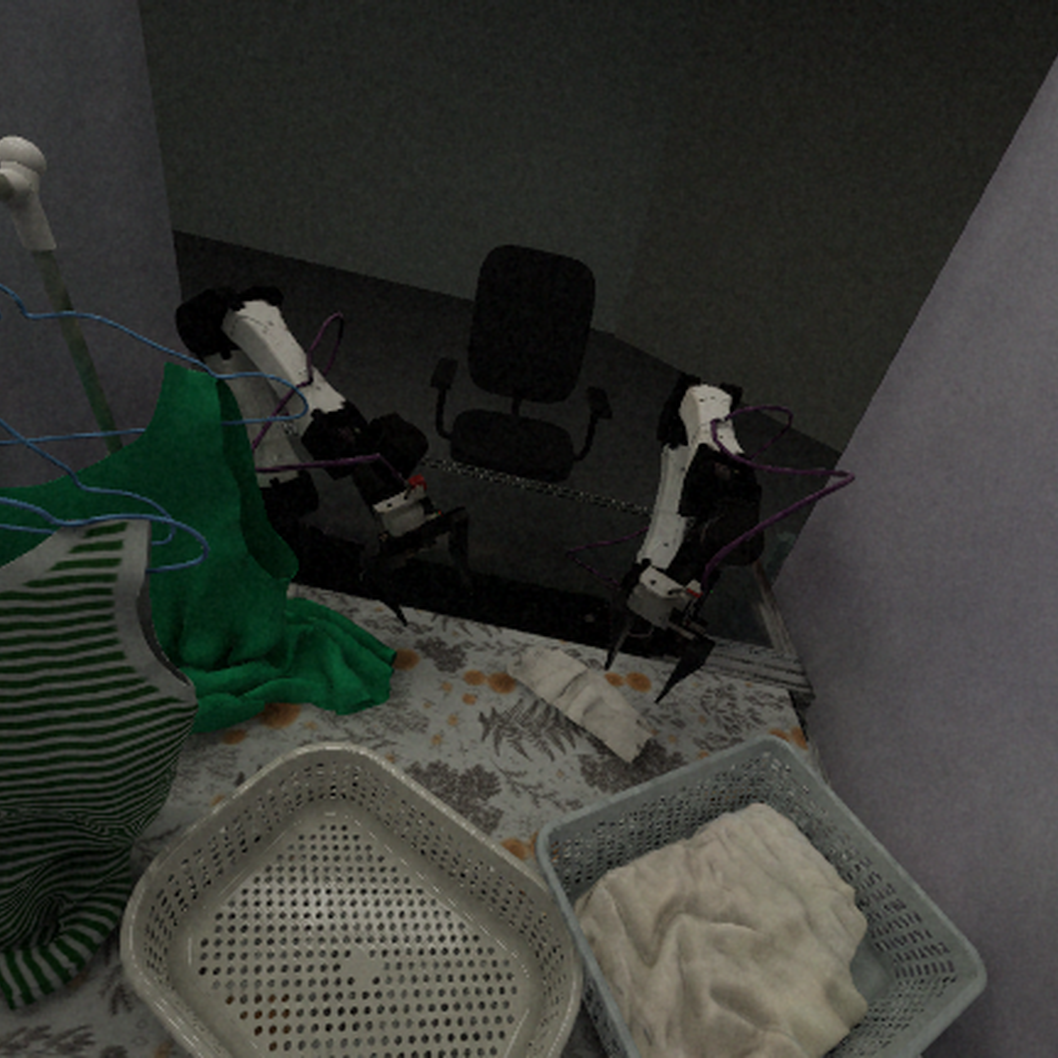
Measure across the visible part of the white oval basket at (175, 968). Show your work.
Actual span ≈ 34.9 cm
Opposite edges: (130, 900), (552, 900)
Span in the image = 552 - 130 = 422 px
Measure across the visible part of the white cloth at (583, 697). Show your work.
Actual span ≈ 20.5 cm
Opposite edges: (527, 654), (643, 743)
Span in the image = sqrt((643 - 527)^2 + (743 - 654)^2) = 146 px
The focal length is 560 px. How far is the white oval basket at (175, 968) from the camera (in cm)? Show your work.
Distance from the camera = focal length * actual span / span in the image = 560 * 34.9 / 422 = 46.3 cm
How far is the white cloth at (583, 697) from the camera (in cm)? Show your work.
Distance from the camera = focal length * actual span / span in the image = 560 * 20.5 / 146 = 78.6 cm
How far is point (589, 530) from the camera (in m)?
1.223
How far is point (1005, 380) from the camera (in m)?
0.689
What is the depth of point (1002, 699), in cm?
59.4
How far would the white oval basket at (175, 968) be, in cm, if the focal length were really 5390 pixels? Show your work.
Distance from the camera = focal length * actual span / span in the image = 5390 * 34.9 / 422 = 445.8 cm
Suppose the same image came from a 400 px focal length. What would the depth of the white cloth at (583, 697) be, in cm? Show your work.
Distance from the camera = focal length * actual span / span in the image = 400 * 20.5 / 146 = 56.2 cm
